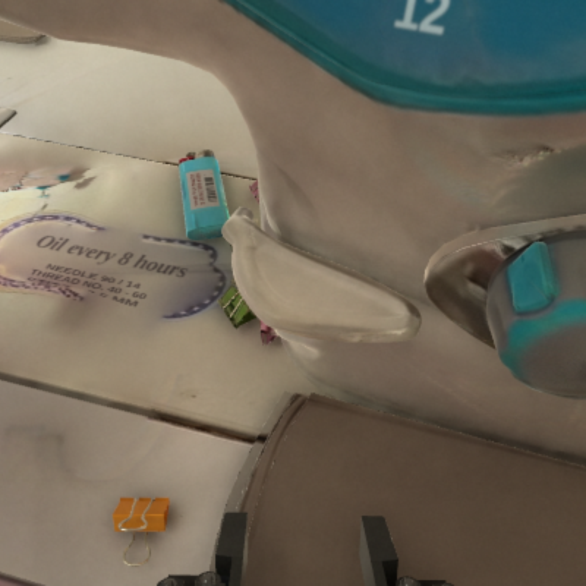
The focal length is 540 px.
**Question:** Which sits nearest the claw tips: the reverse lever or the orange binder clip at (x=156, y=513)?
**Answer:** The orange binder clip

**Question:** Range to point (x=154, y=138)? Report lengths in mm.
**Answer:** 386 millimeters

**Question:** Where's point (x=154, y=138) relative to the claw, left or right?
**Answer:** Left

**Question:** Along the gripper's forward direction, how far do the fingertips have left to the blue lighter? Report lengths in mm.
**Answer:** 188 millimeters

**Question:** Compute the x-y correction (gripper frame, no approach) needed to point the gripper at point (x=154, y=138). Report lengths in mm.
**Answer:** Left: 100 millimeters, then up: 129 millimeters

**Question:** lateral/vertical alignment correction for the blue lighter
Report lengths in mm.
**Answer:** Left: 61 millimeters, then up: 98 millimeters

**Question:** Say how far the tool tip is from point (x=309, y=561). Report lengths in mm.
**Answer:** 30 millimeters

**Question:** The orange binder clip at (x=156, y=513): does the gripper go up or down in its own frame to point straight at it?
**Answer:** Down

